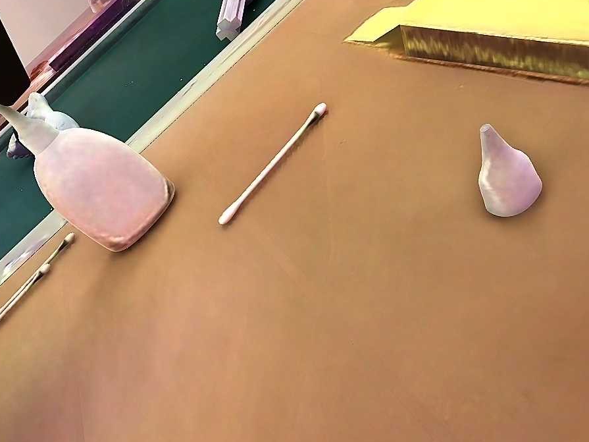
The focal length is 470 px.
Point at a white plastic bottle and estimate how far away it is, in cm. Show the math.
Position in the image: (74, 167)
Endpoints: (69, 221), (129, 146)
Span in pixels = sqrt((129 - 69)**2 + (221 - 146)**2) = 96 px
Actual span ~ 4.7 cm
Distance from the camera = focal length * actual span / span in pixels = 470 * 4.7 / 96 = 23.0 cm
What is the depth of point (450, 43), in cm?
18.0
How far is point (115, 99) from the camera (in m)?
0.491
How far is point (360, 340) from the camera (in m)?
0.132
